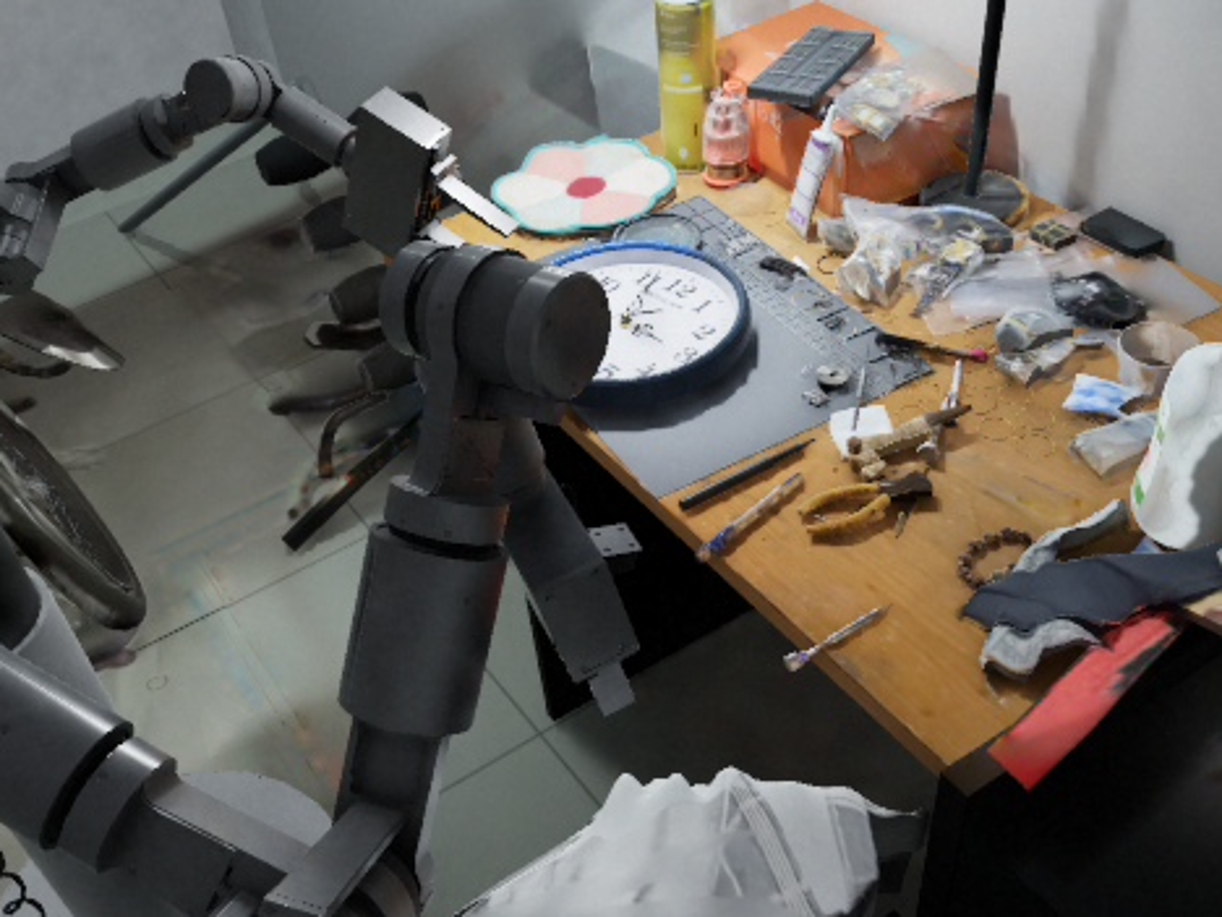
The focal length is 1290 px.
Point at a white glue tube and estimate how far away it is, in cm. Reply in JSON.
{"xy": [805, 186], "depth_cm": 139.6}
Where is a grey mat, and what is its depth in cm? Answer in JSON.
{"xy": [753, 419], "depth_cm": 122.3}
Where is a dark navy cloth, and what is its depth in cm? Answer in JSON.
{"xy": [1108, 591], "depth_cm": 97.4}
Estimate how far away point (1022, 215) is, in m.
1.395
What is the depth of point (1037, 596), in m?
0.992
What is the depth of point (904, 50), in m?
1.482
